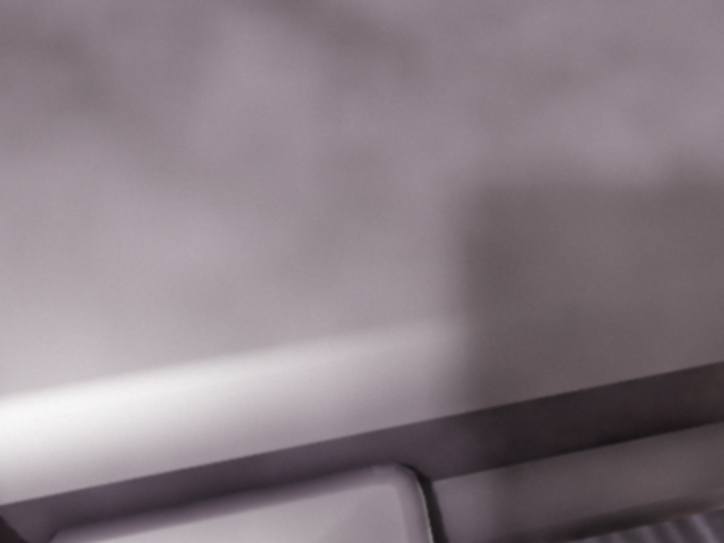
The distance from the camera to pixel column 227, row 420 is 6.6 cm.
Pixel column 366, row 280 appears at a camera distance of 6.7 cm.
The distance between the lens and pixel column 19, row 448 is 6.5 cm.
